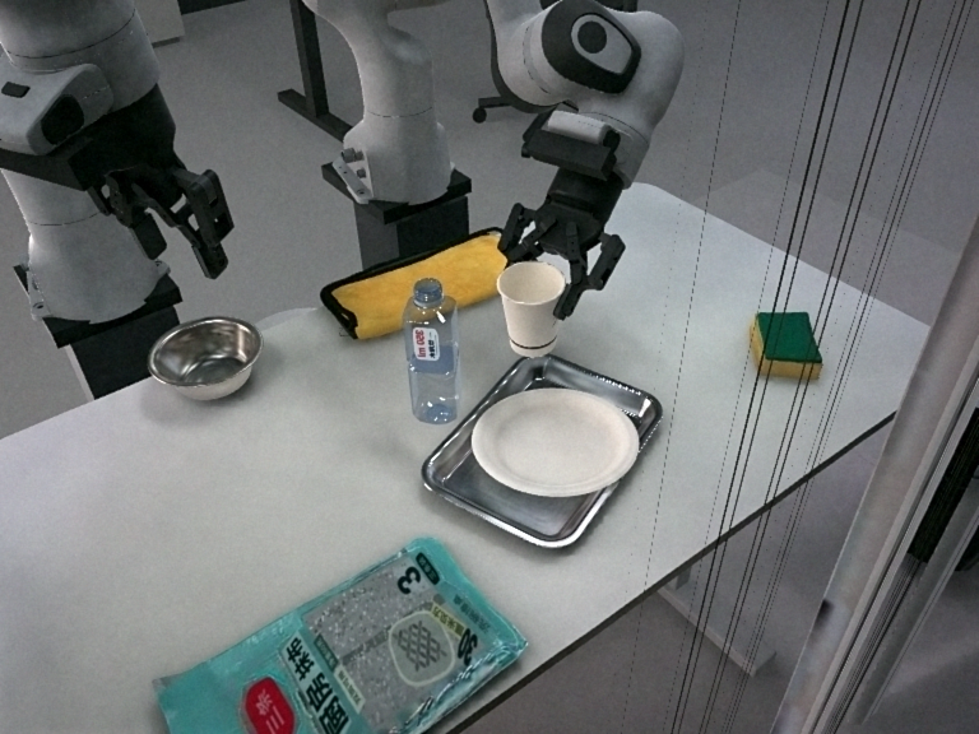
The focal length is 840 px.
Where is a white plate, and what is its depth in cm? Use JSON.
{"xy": [555, 423], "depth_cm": 95.7}
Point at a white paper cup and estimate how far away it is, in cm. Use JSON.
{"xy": [527, 320], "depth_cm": 90.4}
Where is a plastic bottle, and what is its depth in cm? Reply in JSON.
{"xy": [436, 347], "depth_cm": 88.5}
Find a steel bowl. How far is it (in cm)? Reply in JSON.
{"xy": [198, 370], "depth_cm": 105.4}
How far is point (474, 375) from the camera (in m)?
1.035
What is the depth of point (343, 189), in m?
1.396
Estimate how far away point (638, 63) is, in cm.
88.9
